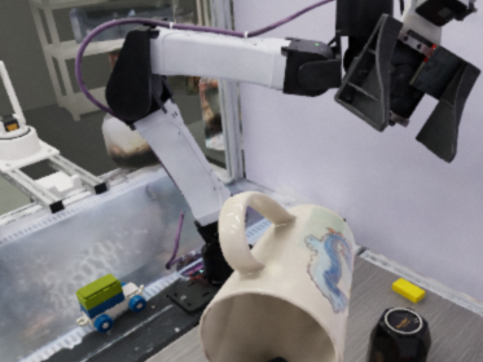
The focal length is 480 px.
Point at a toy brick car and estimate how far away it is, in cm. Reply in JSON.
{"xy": [105, 322], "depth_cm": 76.9}
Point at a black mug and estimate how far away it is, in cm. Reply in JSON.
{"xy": [393, 331], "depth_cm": 60.6}
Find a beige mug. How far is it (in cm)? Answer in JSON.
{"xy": [258, 310], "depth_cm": 38.0}
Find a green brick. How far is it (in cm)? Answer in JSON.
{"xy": [101, 292], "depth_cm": 75.8}
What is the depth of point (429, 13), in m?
0.517
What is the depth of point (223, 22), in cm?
99.2
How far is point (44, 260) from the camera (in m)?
0.952
